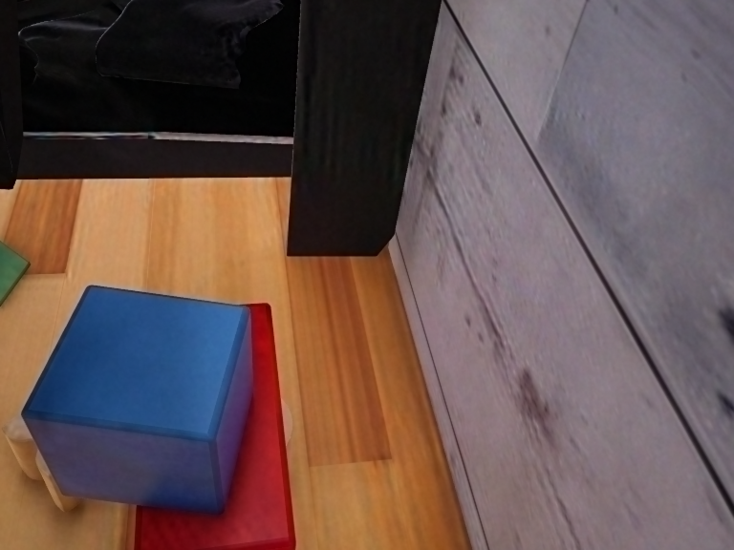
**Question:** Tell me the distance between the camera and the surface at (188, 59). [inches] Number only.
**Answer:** 15.8

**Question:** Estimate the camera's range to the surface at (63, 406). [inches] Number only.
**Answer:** 4.1

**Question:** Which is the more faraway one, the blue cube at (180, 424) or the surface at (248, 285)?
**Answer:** surface at (248, 285)

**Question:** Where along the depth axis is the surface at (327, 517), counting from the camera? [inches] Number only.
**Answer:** 8.6

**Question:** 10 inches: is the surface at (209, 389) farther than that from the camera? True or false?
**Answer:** False.

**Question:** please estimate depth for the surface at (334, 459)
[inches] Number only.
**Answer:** 9.2

